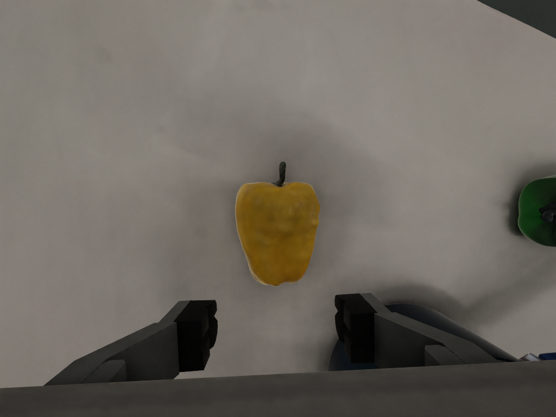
Is the yellow bell pepper seen at (285, 233) out past 0.3 metres from the camera? No.
Find the real distance, not the image one, between the spot at (205, 73) and the yellow bell pepper seen at (285, 233). (Unit: meters) A rough figure will do. Close to 0.19 metres.
Give the depth of the spot at (263, 277) relative to the camera. (Unit: meters) A rough figure will do. Depth: 0.16 metres.
What's the depth of the spot at (289, 248) in this frame? (Unit: meters) A rough figure will do. The camera is 0.16 metres from the spot at (289, 248).
depth from camera for the spot at (205, 73)
(Unit: meters) A rough figure will do. The depth is 0.20 metres.
